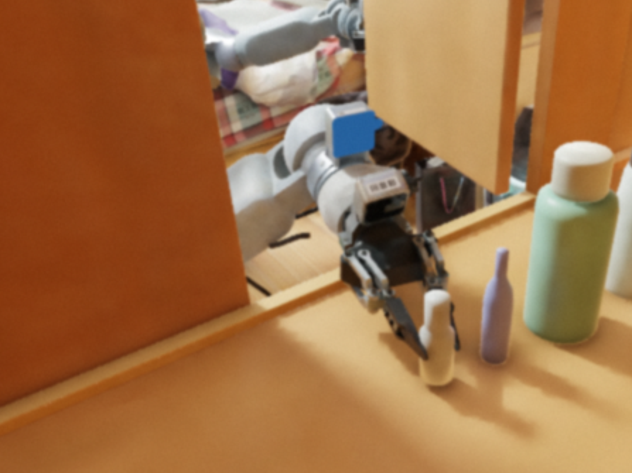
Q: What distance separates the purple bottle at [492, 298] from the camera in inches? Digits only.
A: 19.7
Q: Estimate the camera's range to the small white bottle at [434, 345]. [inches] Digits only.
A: 19.2
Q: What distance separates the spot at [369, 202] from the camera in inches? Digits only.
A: 20.8
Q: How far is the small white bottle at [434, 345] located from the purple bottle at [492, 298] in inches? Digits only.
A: 2.4
